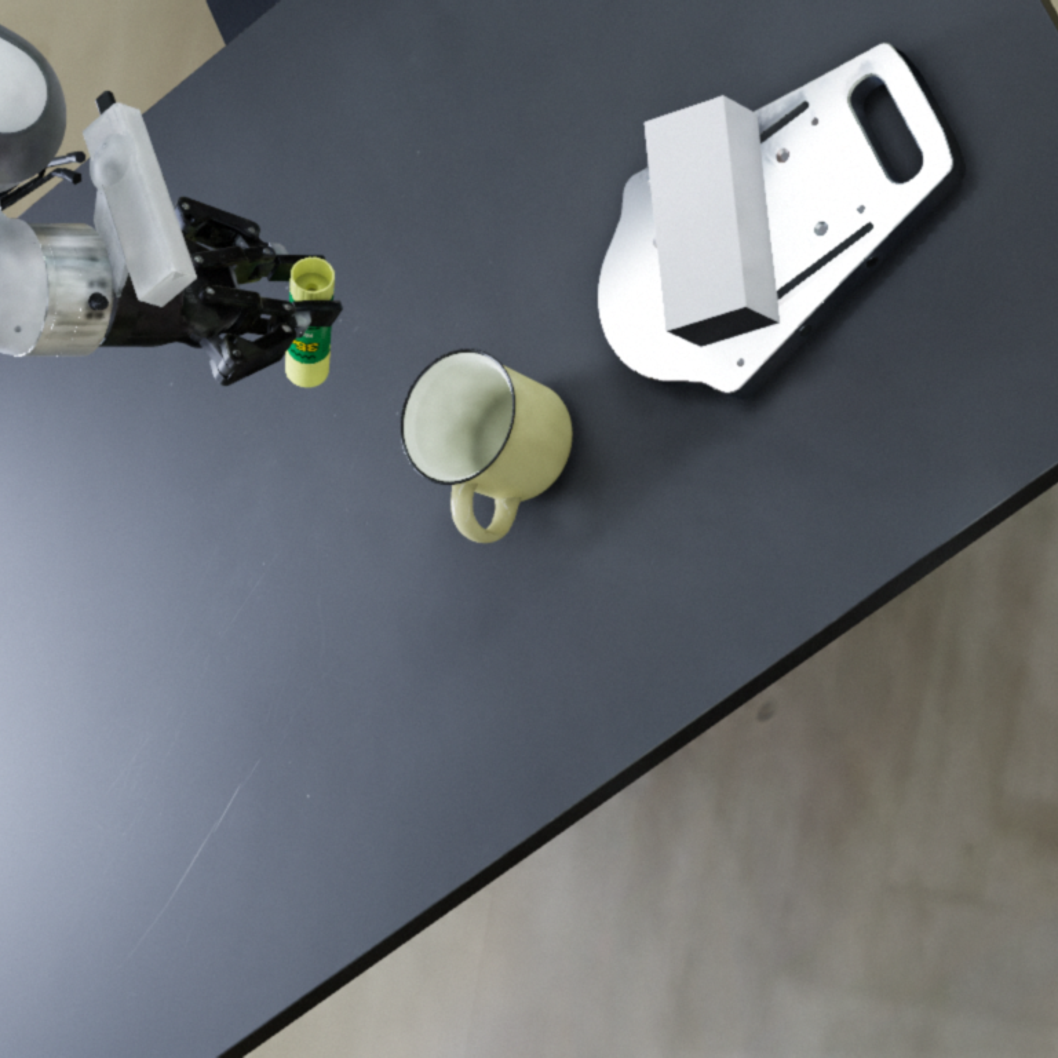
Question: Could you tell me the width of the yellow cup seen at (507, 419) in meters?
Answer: 0.12

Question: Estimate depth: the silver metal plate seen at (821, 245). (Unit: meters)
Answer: 2.88

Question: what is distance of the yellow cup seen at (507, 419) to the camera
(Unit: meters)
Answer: 3.01

